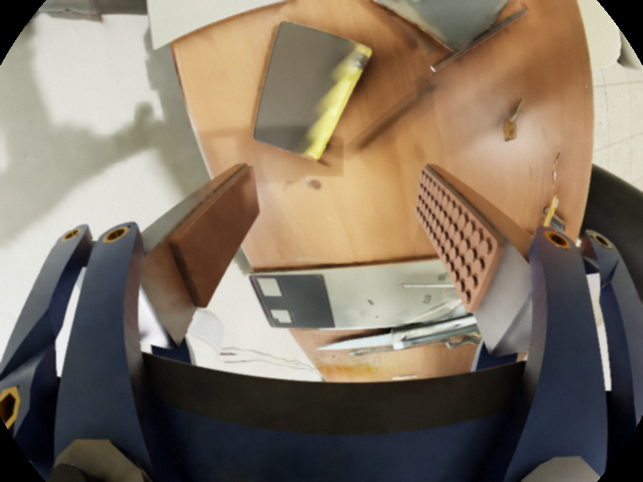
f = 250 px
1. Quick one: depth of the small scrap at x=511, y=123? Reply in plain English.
About 4.1 inches from the camera.
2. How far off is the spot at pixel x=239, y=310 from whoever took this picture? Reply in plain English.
I'd say 18.7 inches.
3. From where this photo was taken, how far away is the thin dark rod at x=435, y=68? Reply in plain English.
About 3.8 inches from the camera.
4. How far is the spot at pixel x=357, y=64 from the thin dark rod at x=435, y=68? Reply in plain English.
I'd say 1.6 inches.
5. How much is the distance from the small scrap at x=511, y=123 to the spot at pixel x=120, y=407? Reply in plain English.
Best guess: 6.9 inches.
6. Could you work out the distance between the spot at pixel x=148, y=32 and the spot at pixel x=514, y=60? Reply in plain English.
27.9 inches
